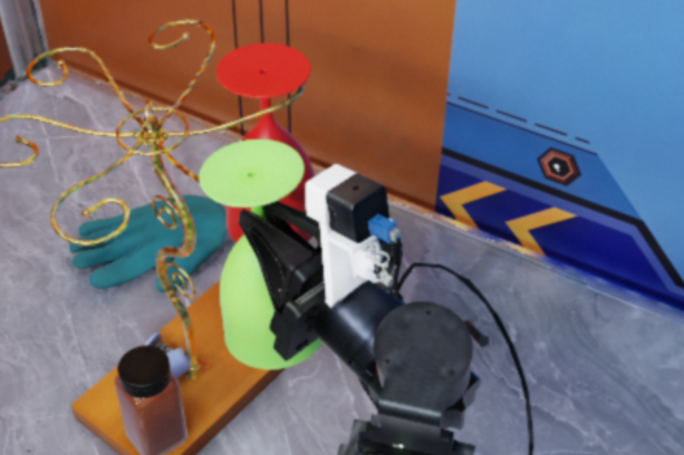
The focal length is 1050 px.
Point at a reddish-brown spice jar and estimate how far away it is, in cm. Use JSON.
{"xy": [163, 418], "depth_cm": 91.1}
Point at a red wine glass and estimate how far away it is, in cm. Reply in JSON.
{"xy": [287, 67], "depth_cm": 83.8}
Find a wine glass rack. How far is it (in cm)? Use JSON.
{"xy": [200, 339], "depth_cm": 104.4}
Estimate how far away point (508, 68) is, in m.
1.06
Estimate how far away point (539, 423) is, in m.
1.00
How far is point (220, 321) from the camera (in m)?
1.06
